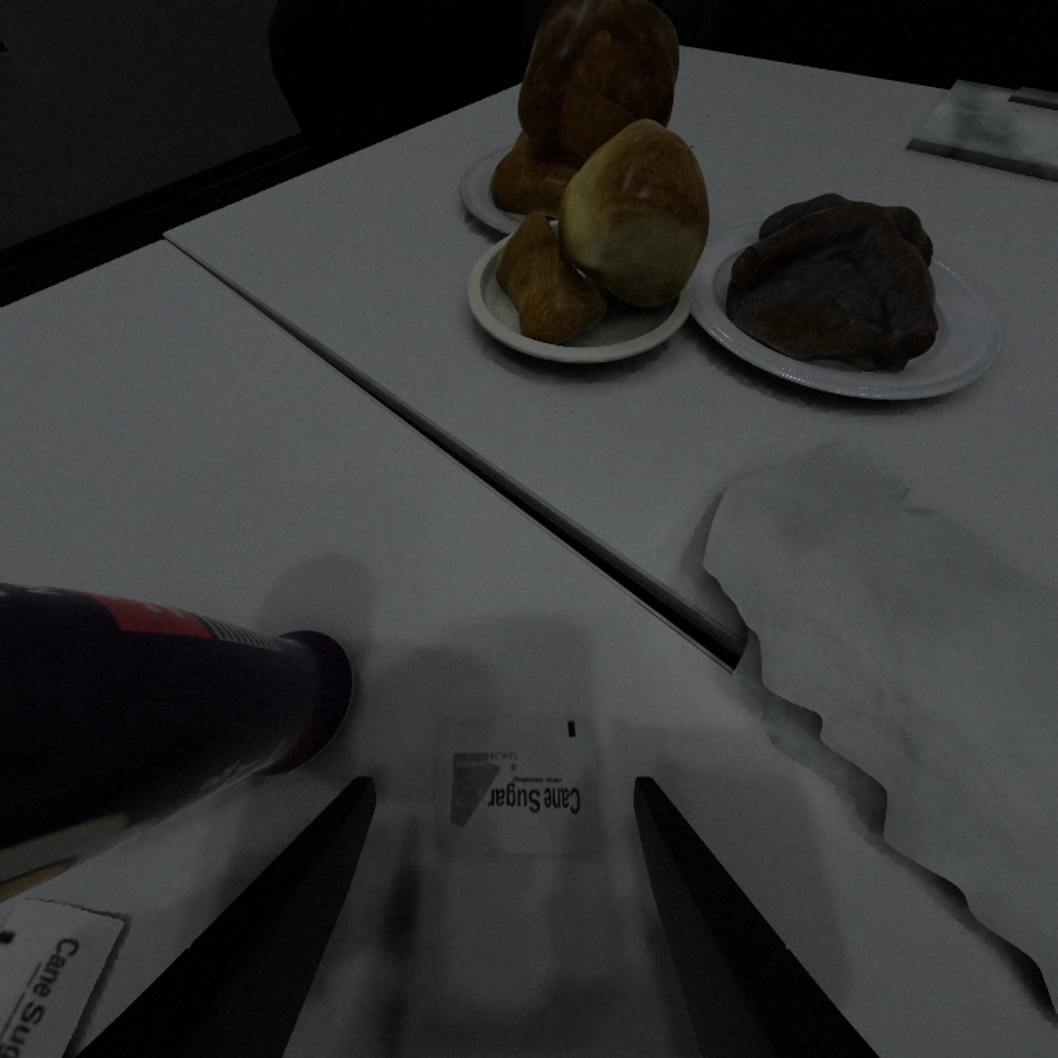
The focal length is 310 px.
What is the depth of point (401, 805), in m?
0.109
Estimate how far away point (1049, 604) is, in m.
0.127
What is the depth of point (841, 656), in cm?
11.1
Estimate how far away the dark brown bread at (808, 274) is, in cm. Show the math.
True size ≈ 11.4 cm
Endpoints: (734, 262), (935, 297)
Apparent size = √((935 − 734)² + (297 − 262)²) = 204 px
Depth = focal length × true size / apparent size = 310 × 11.4 / 204 = 17.3 cm
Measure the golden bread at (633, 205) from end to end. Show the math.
True size ≈ 7.4 cm
Endpoints: (581, 169), (700, 253)
Apparent size = √((700 − 581)² + (253 − 169)²) = 146 px
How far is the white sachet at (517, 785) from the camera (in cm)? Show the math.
True size ≈ 5.6 cm
Endpoints: (437, 785), (597, 785)
Apparent size = 597 − 437 = 160 px
Depth = focal length × true size / apparent size = 310 × 5.6 / 160 = 10.8 cm
